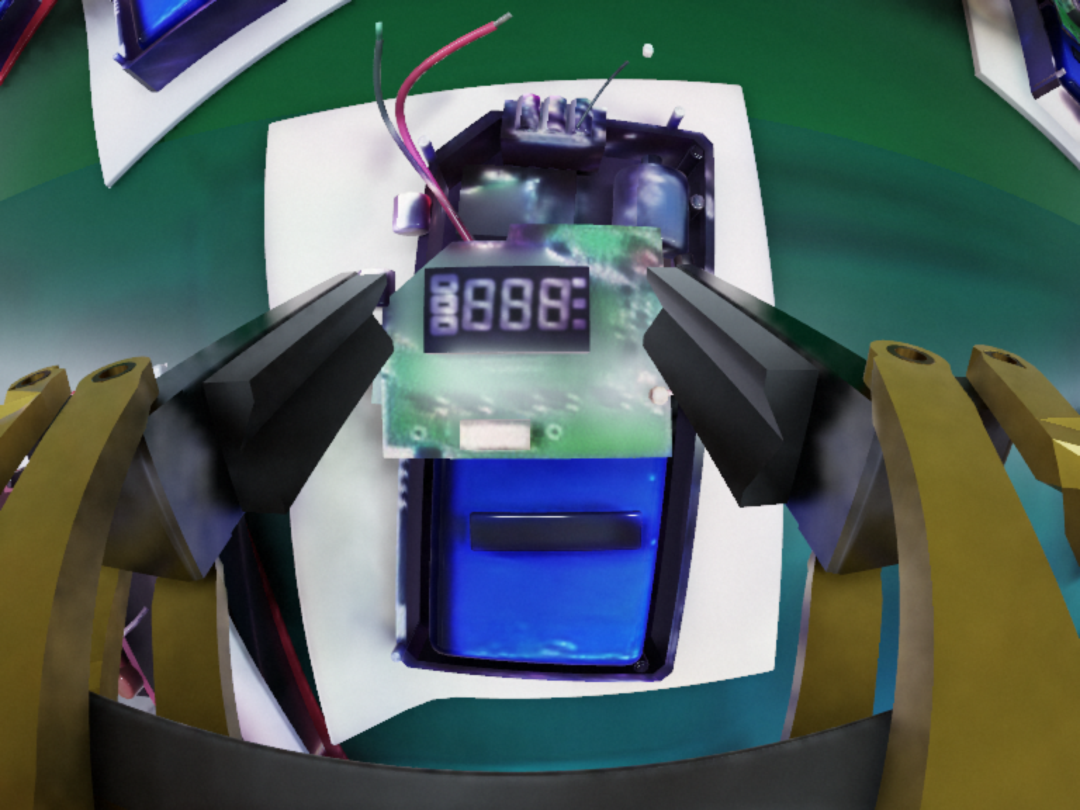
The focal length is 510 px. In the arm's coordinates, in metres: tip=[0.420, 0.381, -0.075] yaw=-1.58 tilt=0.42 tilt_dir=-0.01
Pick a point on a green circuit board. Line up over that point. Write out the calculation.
Green circuit board: at (568, 362)
Going straight down, the gripper lands at: (518, 308)
Offset right in the image ≈ 0.014 m
Offset up in the image ≈ -0.014 m
Image right, in the arm's axes = (cos(yaw), sin(yaw)) = (cos(-1.58), sin(-1.58)) = (-0.009, -1.000)
Image up, in the arm's axes = (-sin(yaw), cos(yaw)) = (1.000, -0.009)
Move = offset right × image right + offset up × image up = 0.014 × (-0.009, -1.000) + (-0.014) × (1.000, -0.009) = (-0.014, -0.014) m
New position = tip + move = (0.420, 0.381) + (-0.014, -0.014) = (0.406, 0.367) m
Distance to move = √((-0.014)² + (-0.014)²) = 0.01980 m
Already lined up (within 0.02 m)? 0.01980 < 0.02, so yes
